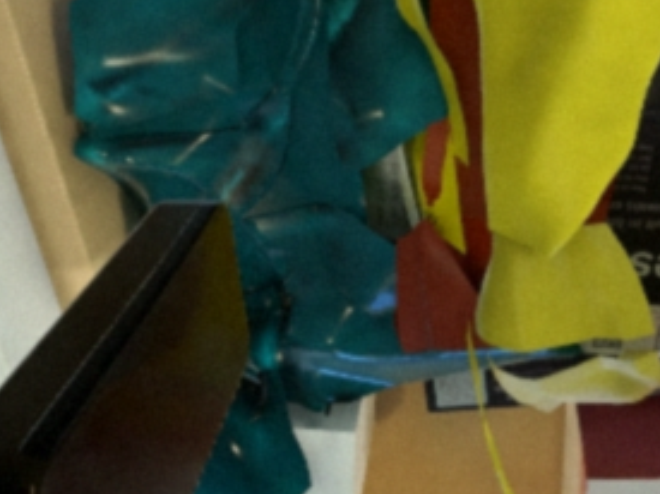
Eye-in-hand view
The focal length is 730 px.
**Question:** Note to self: check how much farther the small white box at pixel [344, 476] is from the camera than the dark teal sheet at pixel [308, 63]. Answer in cm. Answer in JSON.
**Answer:** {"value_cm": 9.5}

**Question:** How far does the camera sit from the point at [579, 116]? Answer in cm. Answer in JSON.
**Answer:** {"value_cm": 15.1}

**Question:** Guess how far the point at [507, 298] is from the lens. Answer in cm. Answer in JSON.
**Answer:** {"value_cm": 18.7}

**Question:** From this vantage point, how far off is the point at [22, 305]? Answer in cm. Answer in JSON.
**Answer:** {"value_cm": 27.3}

**Question:** Tell me how far into the scene the point at [207, 111] sits, measured from the camera. Answer in cm. Answer in JSON.
**Answer:** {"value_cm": 25.1}

**Question:** Now determine: the point at [18, 121] or the point at [66, 435], which is farther from the camera? Answer in JSON.
**Answer:** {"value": "point at [18, 121]"}

**Question:** How far into the scene is the point at [210, 264], counting from the camera? Answer in cm. Answer in JSON.
**Answer:** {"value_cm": 7.9}

